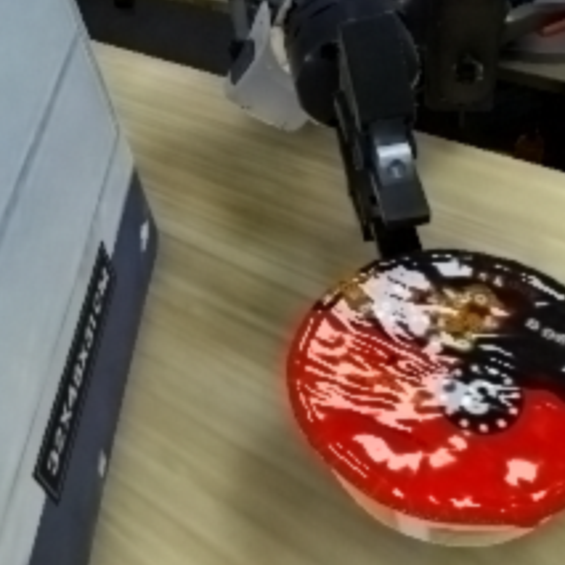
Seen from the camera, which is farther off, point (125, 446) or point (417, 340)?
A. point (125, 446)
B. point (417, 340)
A
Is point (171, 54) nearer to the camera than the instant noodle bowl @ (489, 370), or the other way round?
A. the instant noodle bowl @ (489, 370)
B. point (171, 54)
A
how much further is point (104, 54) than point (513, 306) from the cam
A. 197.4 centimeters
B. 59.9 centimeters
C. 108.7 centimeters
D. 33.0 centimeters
D
